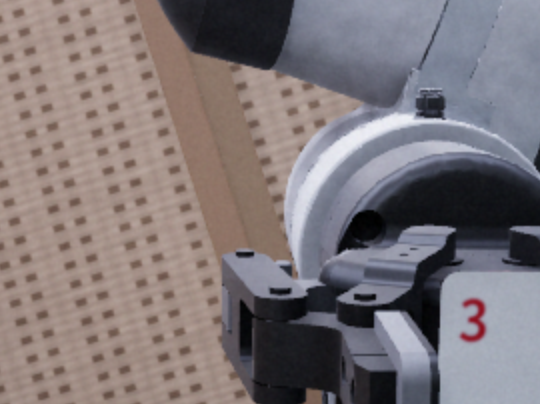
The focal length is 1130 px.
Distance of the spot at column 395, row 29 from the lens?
413 millimetres.
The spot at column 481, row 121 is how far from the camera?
422 millimetres.
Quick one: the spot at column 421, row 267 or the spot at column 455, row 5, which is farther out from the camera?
The spot at column 455, row 5.
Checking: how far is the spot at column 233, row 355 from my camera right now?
276 millimetres.
